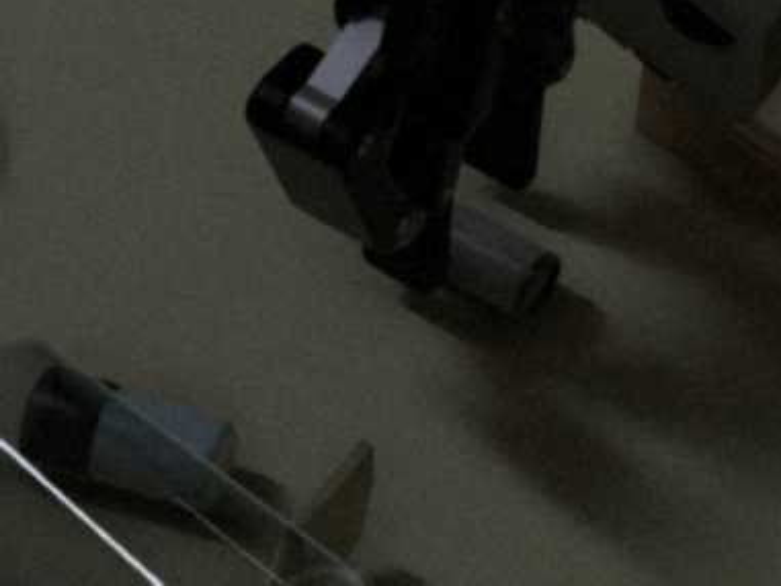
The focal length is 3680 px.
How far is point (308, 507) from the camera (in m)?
0.81
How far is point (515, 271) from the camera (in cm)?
89.5
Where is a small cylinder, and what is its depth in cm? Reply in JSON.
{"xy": [497, 277], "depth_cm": 89.7}
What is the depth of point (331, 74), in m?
0.80
